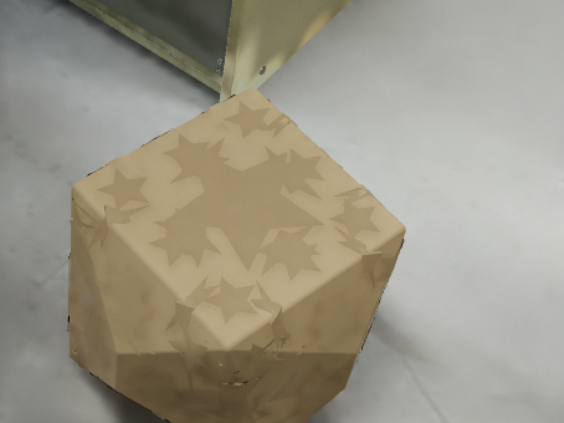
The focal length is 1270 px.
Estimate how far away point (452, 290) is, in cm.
113.5
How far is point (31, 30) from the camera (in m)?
1.261
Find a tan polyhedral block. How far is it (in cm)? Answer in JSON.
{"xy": [169, 245], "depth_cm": 89.8}
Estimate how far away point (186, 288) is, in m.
0.879
